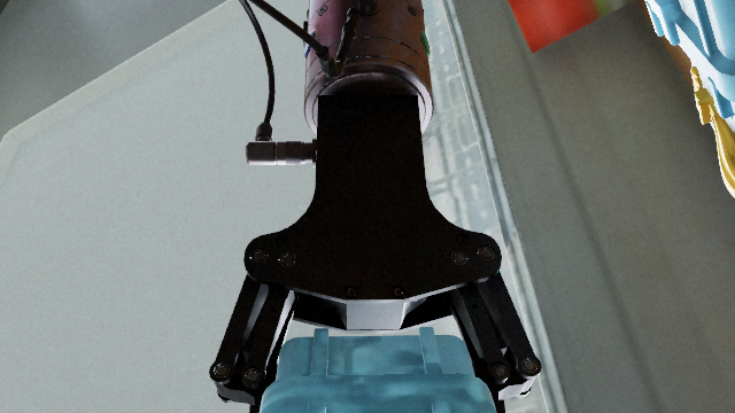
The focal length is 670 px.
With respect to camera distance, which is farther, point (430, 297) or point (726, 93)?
point (430, 297)

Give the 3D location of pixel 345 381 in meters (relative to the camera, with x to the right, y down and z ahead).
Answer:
(-0.006, 0.051, 0.195)

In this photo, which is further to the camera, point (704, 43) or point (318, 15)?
point (318, 15)

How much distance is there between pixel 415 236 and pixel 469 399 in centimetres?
6.8

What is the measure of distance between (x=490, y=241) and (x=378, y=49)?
9.4cm

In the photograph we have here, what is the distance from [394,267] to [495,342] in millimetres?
42

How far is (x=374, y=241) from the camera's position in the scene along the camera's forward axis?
0.785 ft

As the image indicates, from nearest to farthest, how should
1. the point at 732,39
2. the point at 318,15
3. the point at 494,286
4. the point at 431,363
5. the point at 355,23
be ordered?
the point at 732,39, the point at 431,363, the point at 494,286, the point at 355,23, the point at 318,15

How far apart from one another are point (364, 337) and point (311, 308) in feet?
0.11

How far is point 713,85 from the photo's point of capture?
0.20m

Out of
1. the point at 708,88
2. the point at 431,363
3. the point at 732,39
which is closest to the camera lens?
the point at 732,39

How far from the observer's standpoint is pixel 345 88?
281 millimetres

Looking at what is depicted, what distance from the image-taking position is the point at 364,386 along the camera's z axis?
0.19 meters

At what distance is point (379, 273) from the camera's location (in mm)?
231

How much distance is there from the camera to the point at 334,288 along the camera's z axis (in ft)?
0.75

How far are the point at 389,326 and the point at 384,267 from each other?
24mm

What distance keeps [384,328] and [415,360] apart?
0.04m

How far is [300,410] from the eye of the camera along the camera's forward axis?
0.19m

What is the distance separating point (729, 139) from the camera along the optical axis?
0.26 m

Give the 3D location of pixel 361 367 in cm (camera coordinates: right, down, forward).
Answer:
(-0.2, 4.9, 20.6)

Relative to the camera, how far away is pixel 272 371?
0.711 feet

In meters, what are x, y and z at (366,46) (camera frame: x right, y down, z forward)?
(0.000, -0.066, 0.277)

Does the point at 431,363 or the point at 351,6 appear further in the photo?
the point at 351,6
